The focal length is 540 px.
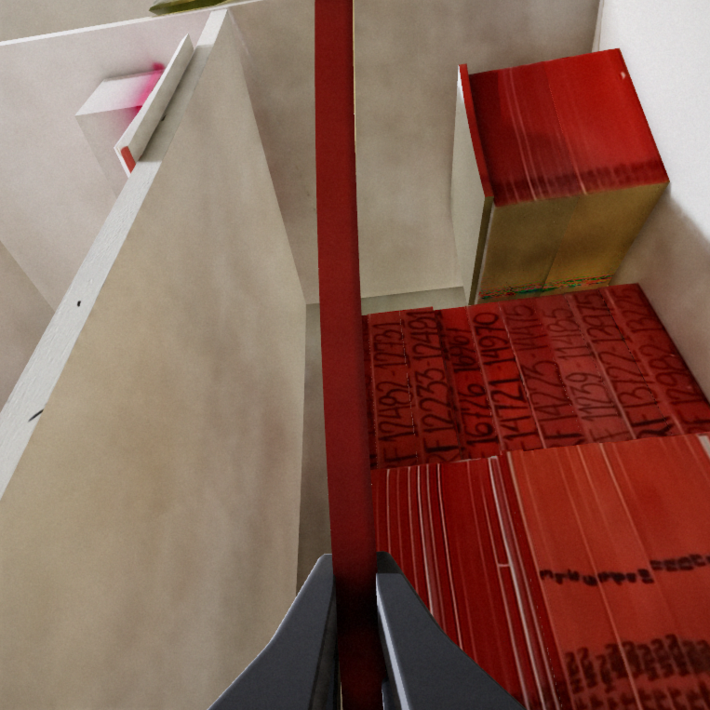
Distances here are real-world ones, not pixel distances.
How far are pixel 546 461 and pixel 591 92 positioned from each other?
364 mm

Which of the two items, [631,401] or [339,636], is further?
[631,401]

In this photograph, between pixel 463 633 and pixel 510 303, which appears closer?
pixel 463 633

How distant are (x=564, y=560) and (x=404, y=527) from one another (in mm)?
97

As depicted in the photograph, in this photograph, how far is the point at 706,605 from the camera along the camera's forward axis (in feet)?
0.953

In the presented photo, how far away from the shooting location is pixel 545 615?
30.1 centimetres

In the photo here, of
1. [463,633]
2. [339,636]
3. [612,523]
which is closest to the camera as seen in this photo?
[339,636]

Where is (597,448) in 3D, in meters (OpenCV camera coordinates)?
(0.163, 0.063, 0.364)

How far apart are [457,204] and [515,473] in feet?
1.278

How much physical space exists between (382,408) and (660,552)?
239 millimetres

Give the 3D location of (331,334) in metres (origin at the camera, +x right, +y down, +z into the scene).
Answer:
(-0.004, -0.004, 0.102)

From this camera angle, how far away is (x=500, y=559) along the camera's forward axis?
1.068ft

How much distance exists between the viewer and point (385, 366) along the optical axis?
0.516m

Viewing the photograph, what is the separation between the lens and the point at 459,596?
1.035ft

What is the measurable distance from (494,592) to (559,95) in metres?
0.448

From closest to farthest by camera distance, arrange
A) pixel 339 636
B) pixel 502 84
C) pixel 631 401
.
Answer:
pixel 339 636, pixel 631 401, pixel 502 84

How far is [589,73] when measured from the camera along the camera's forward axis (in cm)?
51.9

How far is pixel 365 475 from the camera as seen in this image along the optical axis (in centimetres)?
9.8

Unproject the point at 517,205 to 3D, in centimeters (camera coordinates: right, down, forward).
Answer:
(14.4, -13.2, 47.7)

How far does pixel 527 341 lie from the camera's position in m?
0.516

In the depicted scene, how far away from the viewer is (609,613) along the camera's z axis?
296mm

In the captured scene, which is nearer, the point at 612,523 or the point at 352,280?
the point at 352,280

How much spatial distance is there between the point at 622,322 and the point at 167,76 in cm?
44.6
